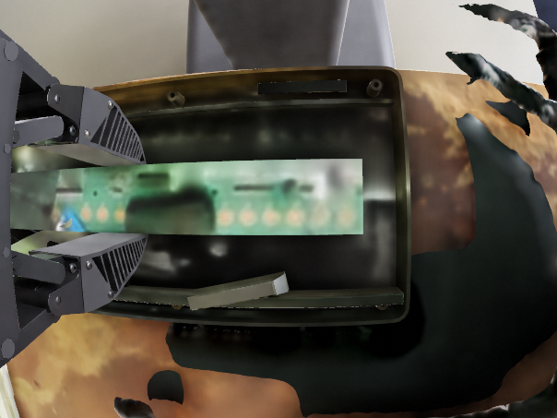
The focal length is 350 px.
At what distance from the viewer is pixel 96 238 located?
152mm

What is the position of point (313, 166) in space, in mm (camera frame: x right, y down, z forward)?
(16, -20, 161)

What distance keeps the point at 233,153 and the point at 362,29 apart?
2.096 ft

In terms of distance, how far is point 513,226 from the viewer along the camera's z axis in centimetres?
17.0

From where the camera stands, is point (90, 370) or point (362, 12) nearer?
point (90, 370)

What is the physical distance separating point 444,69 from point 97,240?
103.1cm

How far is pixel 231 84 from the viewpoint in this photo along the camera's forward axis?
17.9cm

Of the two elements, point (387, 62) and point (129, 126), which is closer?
point (129, 126)

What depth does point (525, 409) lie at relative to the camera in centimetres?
9.8

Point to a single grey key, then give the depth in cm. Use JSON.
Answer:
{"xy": [270, 284], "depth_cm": 16.5}

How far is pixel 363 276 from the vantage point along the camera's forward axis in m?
0.18

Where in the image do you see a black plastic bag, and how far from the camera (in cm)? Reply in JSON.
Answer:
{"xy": [444, 323], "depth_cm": 17.4}

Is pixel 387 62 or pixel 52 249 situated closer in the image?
pixel 52 249

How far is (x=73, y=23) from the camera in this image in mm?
996

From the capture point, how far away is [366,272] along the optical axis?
0.576ft

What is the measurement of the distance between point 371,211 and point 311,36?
322 mm

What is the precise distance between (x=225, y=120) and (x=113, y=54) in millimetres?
1053

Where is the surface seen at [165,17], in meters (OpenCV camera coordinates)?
(-0.365, -0.613, 0.963)

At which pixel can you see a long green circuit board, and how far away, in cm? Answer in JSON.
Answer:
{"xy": [297, 208], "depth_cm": 16.2}

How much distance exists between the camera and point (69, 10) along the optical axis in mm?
998
